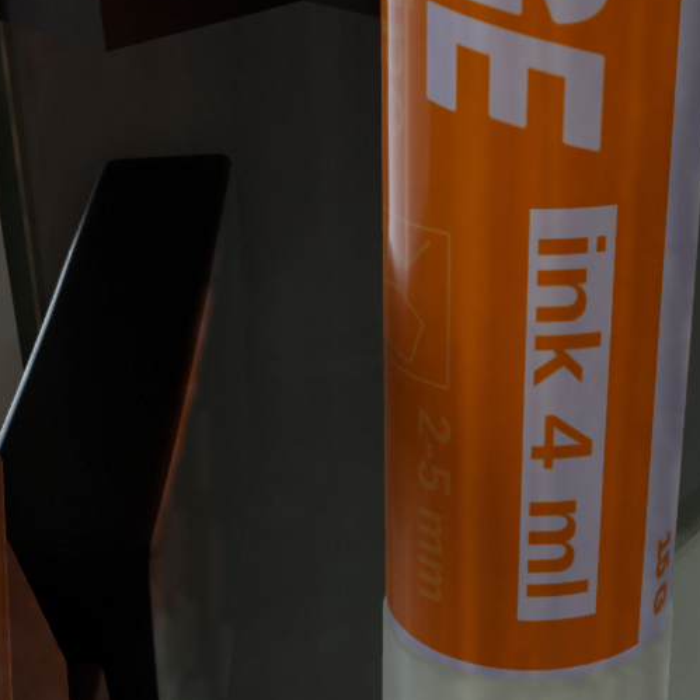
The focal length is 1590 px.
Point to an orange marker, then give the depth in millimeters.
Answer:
(573, 218), 73 millimeters

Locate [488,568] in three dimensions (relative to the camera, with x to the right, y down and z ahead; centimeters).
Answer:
(0.7, 1.1, 8.4)

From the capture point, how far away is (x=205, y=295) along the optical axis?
0.237 ft

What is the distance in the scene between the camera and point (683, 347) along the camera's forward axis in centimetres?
8.3

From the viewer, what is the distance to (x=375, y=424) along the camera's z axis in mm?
148

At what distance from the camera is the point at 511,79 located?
7.0cm

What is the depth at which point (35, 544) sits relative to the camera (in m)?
0.058

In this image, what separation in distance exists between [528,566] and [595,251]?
0.018 meters

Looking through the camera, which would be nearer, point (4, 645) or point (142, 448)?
point (4, 645)

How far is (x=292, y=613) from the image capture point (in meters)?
0.147

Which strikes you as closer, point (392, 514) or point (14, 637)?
point (14, 637)

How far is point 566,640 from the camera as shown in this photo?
0.086 m

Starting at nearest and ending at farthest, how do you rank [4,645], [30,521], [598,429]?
[4,645]
[30,521]
[598,429]

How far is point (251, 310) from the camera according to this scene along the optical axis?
130 mm

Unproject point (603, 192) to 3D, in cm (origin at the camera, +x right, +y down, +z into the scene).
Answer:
(1.2, -0.7, 7.3)
